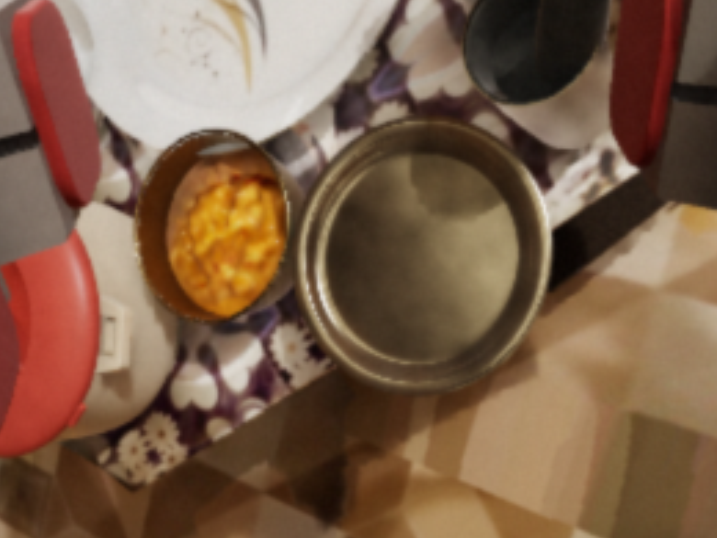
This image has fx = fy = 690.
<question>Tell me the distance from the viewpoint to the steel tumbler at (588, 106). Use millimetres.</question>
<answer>I'd say 327mm.</answer>
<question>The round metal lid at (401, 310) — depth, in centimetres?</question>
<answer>I'd say 38.5cm.</answer>
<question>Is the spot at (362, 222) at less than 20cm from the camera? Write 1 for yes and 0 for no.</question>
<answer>0</answer>
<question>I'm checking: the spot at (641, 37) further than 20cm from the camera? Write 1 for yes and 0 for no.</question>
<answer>0</answer>
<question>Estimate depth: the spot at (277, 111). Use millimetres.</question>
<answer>454mm from the camera.</answer>
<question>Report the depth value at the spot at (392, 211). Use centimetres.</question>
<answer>It's about 39.2cm away.</answer>
